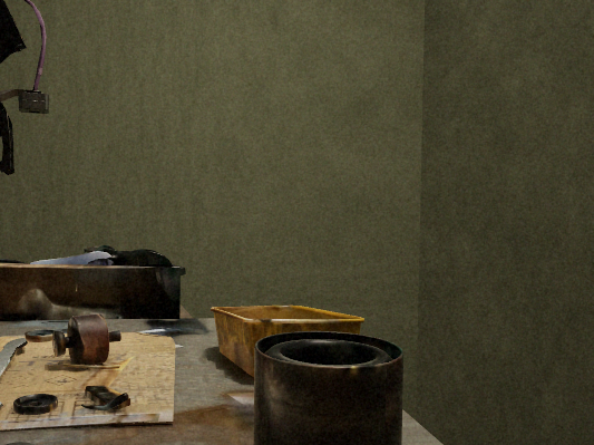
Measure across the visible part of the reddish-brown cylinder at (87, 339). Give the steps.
True size ≈ 8.7 cm
Edges: (52, 339), (121, 339)
Size in pixels = 121 - 52 = 69 px
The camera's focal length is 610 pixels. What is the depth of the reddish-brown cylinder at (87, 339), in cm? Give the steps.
Depth = focal length × true size / size in pixels = 610 × 8.7 / 69 = 76.9 cm
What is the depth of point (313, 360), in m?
0.534
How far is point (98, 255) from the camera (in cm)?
110.7
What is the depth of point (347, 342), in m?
0.532
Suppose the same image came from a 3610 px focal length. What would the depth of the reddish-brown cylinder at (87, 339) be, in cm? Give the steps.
Depth = focal length × true size / size in pixels = 3610 × 8.7 / 69 = 455.2 cm
